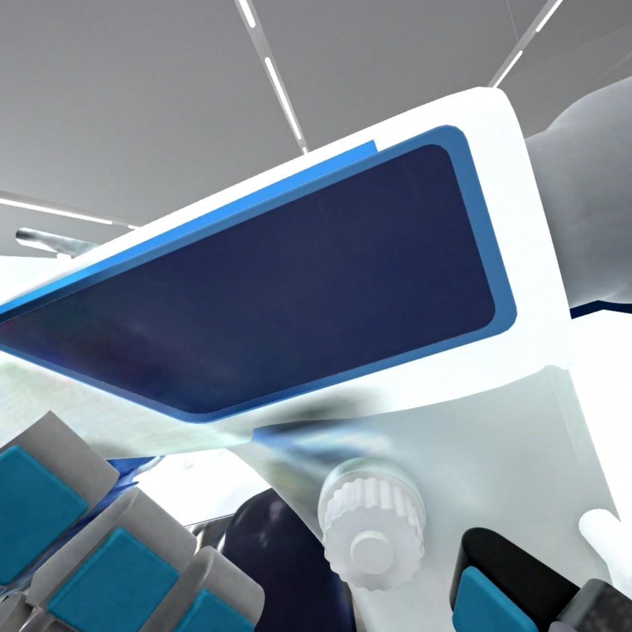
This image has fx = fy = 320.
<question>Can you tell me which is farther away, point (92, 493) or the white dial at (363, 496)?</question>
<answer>The white dial at (363, 496)</answer>
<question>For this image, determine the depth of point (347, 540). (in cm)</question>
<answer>9.8 centimetres</answer>
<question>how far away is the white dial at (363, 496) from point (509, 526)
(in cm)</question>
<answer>5.6 centimetres</answer>
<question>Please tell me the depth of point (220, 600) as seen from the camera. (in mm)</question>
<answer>90 millimetres</answer>
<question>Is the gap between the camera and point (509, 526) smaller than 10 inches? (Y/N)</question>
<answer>Y</answer>
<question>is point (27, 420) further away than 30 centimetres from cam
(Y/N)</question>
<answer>N</answer>
